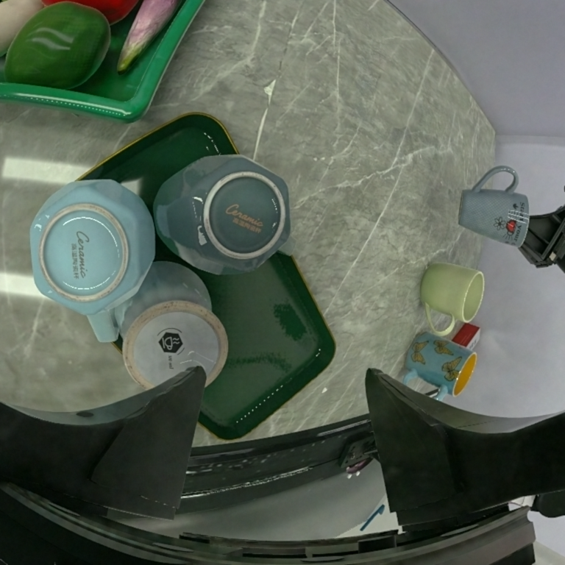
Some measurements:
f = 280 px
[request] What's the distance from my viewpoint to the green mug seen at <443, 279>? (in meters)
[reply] 0.396 m
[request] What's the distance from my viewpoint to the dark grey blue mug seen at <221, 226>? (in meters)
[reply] 0.143 m
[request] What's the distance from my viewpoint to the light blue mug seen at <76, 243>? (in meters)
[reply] 0.108 m
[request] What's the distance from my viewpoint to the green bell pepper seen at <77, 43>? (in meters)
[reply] 0.101 m
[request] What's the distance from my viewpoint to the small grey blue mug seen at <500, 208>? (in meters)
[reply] 0.252 m
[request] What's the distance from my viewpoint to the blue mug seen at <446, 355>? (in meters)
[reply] 0.407 m
